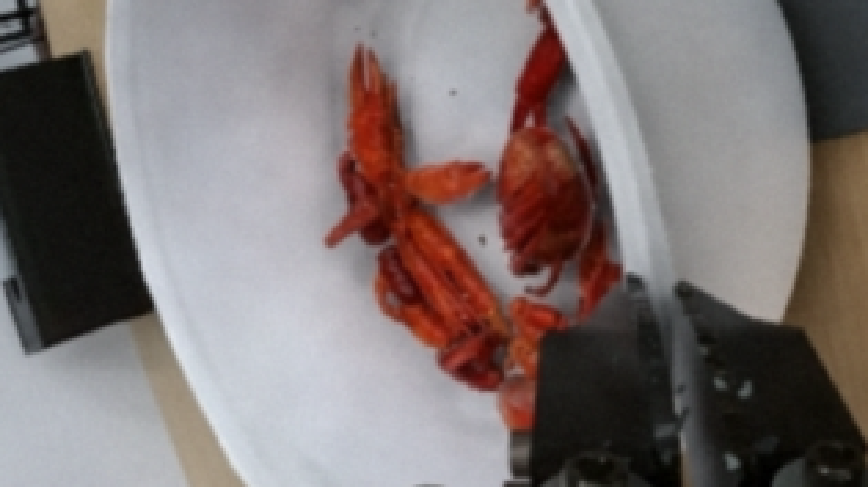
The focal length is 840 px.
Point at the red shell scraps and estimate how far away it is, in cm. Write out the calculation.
Position in the image: (535, 160)
Opposite edges: (538, 126), (557, 280)
Apparent span = sqrt((557 - 538)**2 + (280 - 126)**2) = 155 px
True span ~ 4.1 cm
Depth = focal length * true span / apparent span = 840 * 4.1 / 155 = 22.2 cm
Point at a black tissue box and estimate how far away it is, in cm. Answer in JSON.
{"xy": [15, 226], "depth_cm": 49.7}
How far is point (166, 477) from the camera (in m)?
0.67
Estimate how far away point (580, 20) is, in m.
0.11
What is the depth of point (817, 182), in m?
0.19
